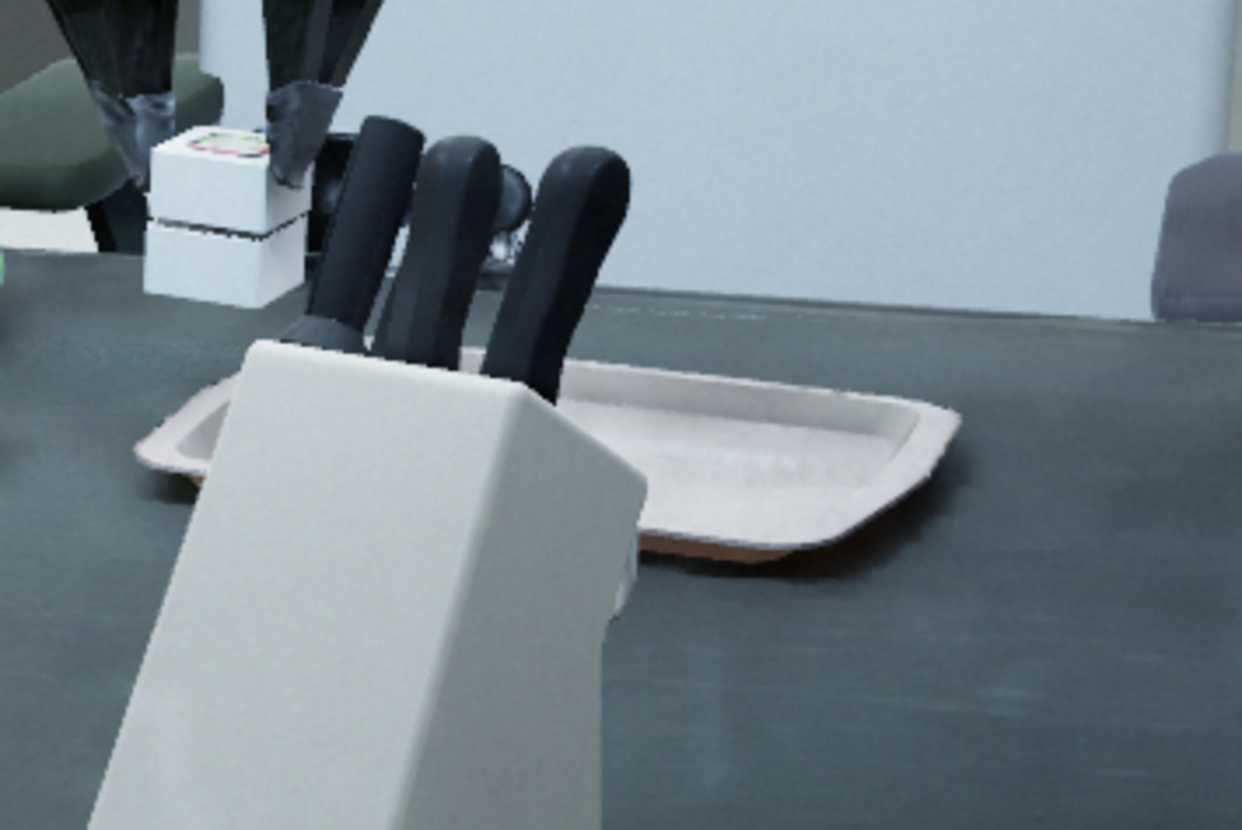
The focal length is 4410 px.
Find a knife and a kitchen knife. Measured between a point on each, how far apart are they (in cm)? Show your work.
Knife: at (544, 320), depth ≈ 92.7 cm
Kitchen knife: at (435, 306), depth ≈ 94.5 cm
Offset across the image ≈ 2.2 cm
Depth offset = 94.5 - 92.7 = 1.8 cm
Straight-line distance = sqrt(offset across the image^2 + depth offset^2) = sqrt(2.2^2 + 1.8^2) = 2.8 cm
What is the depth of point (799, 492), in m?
1.284
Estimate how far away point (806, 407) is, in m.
1.347
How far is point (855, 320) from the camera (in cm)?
146.9
